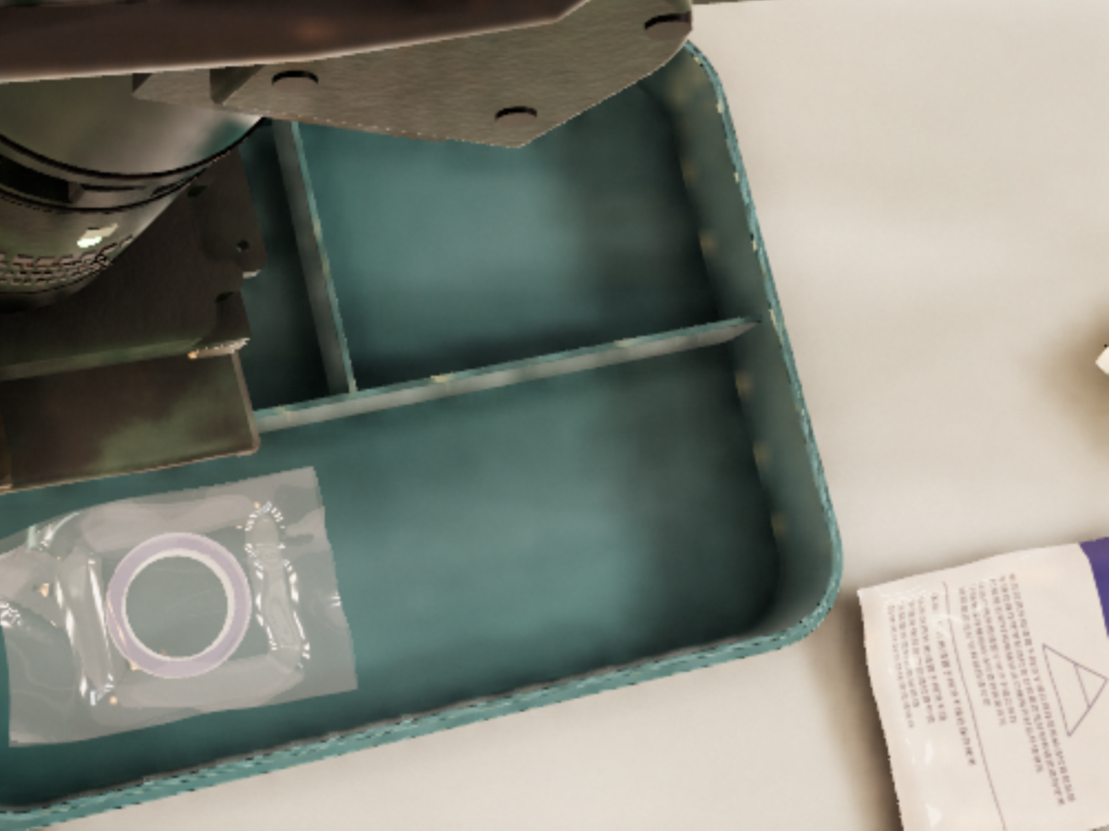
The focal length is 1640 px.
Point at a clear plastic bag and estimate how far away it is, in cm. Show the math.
Location: (210, 588)
Edges: (4, 638), (335, 576)
Span in the image = √((335 - 4)² + (638 - 576)²) = 337 px
Real span ≈ 7.6 cm
Depth = focal length · real span / span in the image = 1640 · 7.6 / 337 = 37.0 cm
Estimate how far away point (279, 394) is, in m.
0.396
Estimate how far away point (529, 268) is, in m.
0.413
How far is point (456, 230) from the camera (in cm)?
41.1
